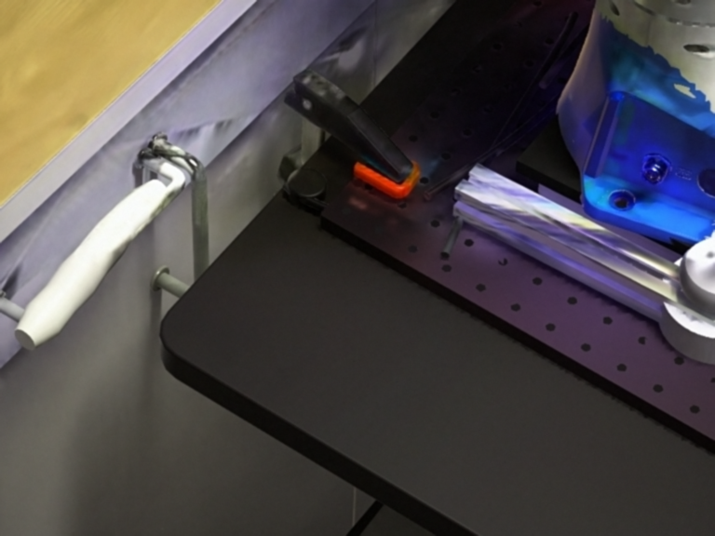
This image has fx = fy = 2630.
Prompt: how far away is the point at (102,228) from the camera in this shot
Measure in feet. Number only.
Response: 5.0

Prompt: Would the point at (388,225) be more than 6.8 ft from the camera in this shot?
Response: nope

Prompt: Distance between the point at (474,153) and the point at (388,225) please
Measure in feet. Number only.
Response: 0.3

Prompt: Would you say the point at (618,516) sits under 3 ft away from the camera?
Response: nope

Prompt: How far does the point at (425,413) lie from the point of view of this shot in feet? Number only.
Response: 5.1

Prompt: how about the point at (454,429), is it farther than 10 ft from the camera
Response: nope

